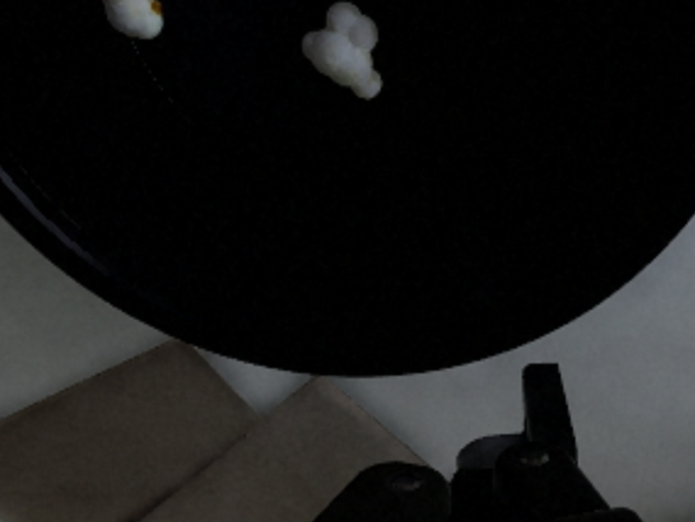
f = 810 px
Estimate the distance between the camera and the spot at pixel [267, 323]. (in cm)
20.4 centimetres
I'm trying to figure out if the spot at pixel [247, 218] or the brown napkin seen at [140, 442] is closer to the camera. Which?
the spot at pixel [247, 218]
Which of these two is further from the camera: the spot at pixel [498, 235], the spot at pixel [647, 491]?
the spot at pixel [647, 491]
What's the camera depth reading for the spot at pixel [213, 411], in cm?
28.2 centimetres
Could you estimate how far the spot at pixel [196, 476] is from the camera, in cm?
29.3 centimetres
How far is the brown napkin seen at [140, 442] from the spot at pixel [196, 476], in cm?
2.2 centimetres
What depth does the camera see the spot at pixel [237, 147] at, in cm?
23.6 centimetres
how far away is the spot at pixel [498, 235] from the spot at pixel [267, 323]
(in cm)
6.3 centimetres
